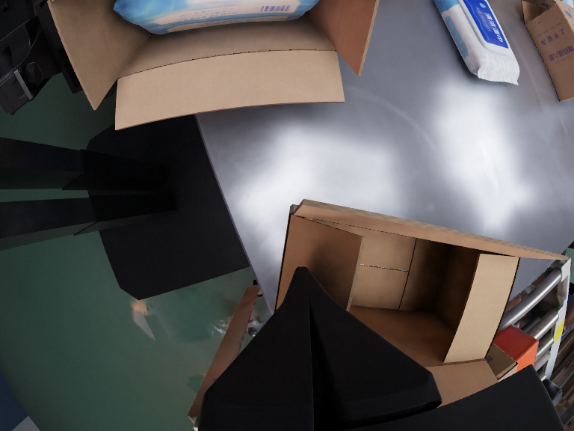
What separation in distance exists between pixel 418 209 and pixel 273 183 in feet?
0.473

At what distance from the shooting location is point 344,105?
21.9 cm

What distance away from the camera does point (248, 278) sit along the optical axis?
0.969 metres

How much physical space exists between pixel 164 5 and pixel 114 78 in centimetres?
6.5

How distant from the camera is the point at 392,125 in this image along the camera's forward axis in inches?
8.63

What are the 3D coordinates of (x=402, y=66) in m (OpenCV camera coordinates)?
(0.122, -0.156, 0.213)

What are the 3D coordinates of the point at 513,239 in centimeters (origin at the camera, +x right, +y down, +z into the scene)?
(28.7, 3.0, 22.6)

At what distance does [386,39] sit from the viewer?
21.1 cm

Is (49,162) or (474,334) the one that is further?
(49,162)

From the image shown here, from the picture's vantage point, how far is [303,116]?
0.723 ft

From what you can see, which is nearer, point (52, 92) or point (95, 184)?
point (95, 184)

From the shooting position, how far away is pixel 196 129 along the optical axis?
68.3cm

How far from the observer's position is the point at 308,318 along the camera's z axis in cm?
6.2

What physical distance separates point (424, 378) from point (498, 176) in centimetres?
30.1

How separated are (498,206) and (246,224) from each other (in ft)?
0.943

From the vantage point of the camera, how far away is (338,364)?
4.3cm

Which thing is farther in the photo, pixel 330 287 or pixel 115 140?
pixel 115 140
